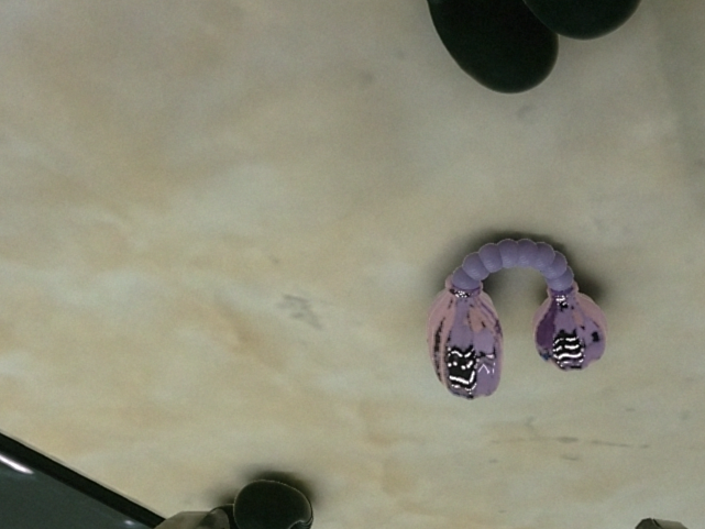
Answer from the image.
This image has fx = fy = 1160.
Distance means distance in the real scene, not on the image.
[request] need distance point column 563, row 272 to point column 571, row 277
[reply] 0.2 cm
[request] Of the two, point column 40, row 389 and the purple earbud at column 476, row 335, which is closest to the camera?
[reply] the purple earbud at column 476, row 335
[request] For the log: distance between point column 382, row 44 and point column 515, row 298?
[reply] 6.1 cm
